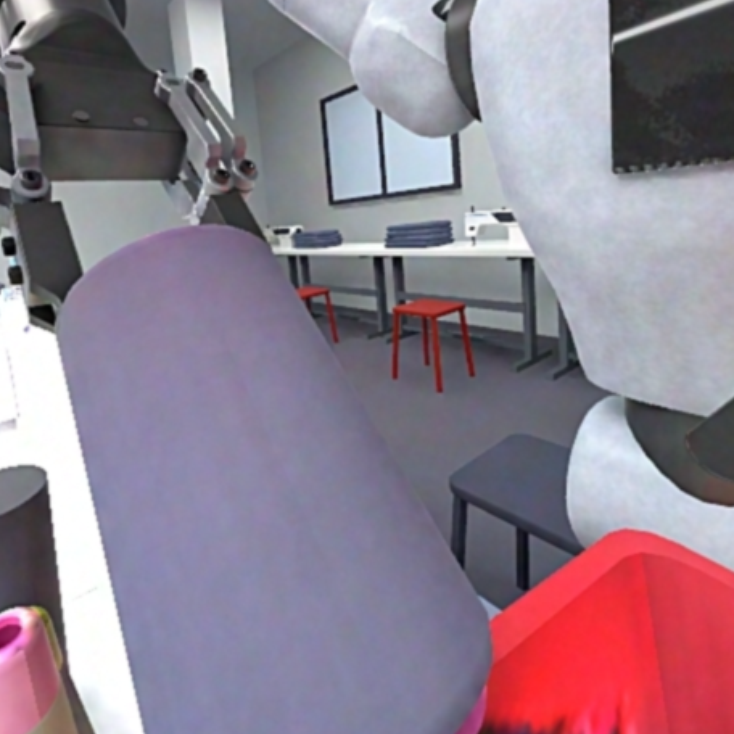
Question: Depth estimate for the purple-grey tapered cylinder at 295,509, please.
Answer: The depth of the purple-grey tapered cylinder at 295,509 is 0.079 meters.

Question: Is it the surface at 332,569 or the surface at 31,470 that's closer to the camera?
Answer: Between the surface at 332,569 and the surface at 31,470, the one that comes first in depth is the surface at 332,569.

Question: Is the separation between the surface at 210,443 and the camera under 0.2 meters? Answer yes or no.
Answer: yes

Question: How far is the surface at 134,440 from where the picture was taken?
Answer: Along the camera's viewing axis, the surface at 134,440 is 0.079 meters out.

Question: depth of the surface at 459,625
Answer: From the lens, the surface at 459,625 is about 0.088 meters away.

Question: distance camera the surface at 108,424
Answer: From where the picture was taken, the surface at 108,424 is about 0.081 meters away.

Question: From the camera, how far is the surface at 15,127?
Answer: The surface at 15,127 appears at a camera distance of 0.091 meters.

